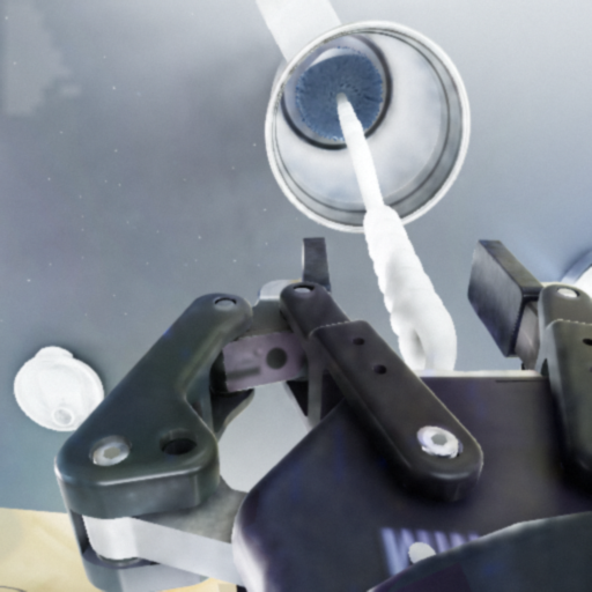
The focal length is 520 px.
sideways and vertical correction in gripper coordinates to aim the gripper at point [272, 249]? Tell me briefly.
It's 56 mm left and 114 mm down.
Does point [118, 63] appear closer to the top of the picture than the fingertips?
Yes.
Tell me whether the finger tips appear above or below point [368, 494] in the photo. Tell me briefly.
The finger tips appear above point [368, 494] in the photo.
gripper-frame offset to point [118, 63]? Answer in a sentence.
The gripper-frame move from the fingertips to point [118, 63] is 174 mm left, 41 mm up and 292 mm forward.
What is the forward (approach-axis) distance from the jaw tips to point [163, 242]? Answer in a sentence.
Along the gripper's pointing direction, point [163, 242] lies ahead of the fingertips by 286 mm.
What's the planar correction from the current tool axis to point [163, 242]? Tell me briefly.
You'd move 155 mm left and 108 mm down.
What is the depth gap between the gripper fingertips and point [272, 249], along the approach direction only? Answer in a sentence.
To be level with point [272, 249], the gripper must still advance 285 mm.
